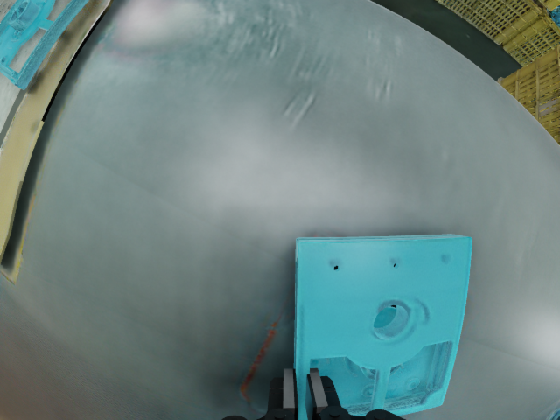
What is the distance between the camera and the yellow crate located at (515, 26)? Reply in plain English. It's about 722 millimeters away.
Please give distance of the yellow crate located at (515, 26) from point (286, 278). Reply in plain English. Looks like 1512 millimeters.
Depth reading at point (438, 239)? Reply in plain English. Close to 126 millimeters.
